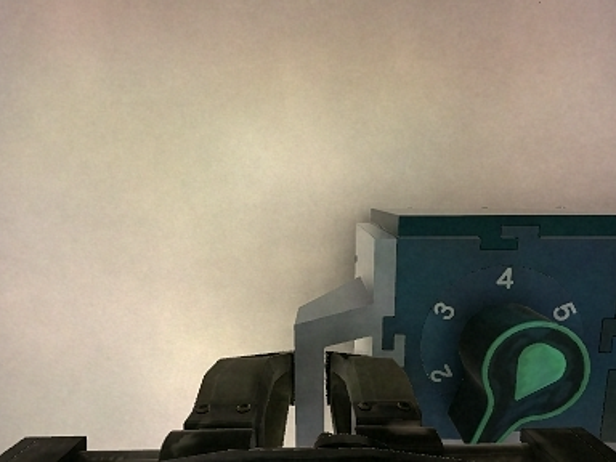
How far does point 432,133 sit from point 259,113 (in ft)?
0.43

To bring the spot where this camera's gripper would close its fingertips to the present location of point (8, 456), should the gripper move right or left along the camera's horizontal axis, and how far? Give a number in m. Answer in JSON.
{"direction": "left", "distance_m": 0.075}

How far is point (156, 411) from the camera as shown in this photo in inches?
10.40

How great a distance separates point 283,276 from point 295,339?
101mm

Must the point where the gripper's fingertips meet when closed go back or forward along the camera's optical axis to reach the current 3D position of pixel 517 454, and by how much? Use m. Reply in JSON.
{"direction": "back", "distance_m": 0.096}

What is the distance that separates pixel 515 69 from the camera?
20.0cm

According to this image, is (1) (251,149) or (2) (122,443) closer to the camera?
(1) (251,149)

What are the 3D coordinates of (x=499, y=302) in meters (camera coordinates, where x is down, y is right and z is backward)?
(0.033, 0.088, -0.131)

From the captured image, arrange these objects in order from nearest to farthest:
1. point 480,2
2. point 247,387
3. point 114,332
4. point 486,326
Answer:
point 247,387 < point 486,326 < point 480,2 < point 114,332

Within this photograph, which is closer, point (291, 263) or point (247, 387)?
point (247, 387)

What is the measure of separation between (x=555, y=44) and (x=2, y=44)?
41.8 cm

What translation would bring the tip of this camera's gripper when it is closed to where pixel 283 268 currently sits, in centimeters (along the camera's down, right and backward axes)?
(-4.4, -2.2, -6.8)

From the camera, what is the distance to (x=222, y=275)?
0.24 m

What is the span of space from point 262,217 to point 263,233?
0.01 m

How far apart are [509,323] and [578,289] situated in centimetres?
4.6

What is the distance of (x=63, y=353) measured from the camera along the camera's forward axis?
0.27 m

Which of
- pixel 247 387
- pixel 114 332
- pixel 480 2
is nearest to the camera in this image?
pixel 247 387

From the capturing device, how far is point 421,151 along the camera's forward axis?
0.701 feet

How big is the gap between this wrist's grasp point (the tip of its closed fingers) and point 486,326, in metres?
0.09

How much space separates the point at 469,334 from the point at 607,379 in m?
0.07

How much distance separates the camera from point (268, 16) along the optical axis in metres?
0.21

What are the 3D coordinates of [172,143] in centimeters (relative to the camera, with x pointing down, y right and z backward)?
(-6.9, -10.7, -23.3)

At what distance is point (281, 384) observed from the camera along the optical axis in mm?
142

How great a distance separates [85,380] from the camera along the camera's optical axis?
268 mm

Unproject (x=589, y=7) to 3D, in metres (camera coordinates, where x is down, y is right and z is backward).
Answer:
(-0.151, 0.190, -0.191)

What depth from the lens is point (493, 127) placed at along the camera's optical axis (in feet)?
0.68

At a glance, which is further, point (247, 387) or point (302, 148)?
point (302, 148)
